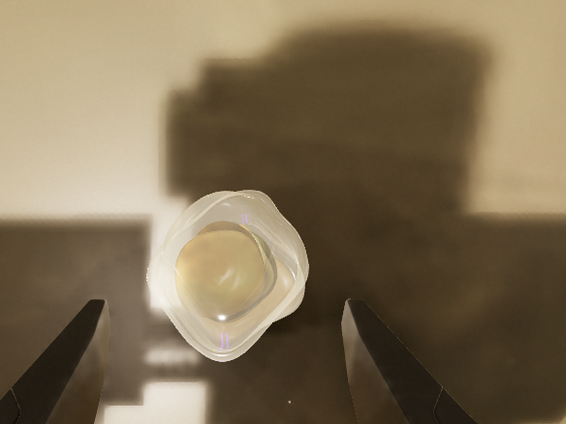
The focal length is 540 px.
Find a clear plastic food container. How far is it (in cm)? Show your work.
Location: (245, 266)
Edges: (169, 319), (287, 220)
Size in pixels = √((287 − 169)² + (319 − 220)²) = 154 px
Physical size ≈ 4.4 cm
Depth = focal length × physical size ÷ size in pixels = 540 × 4.4 ÷ 154 = 15.4 cm
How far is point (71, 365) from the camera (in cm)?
11.6
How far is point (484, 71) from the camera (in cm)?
16.6
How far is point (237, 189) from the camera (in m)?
0.170
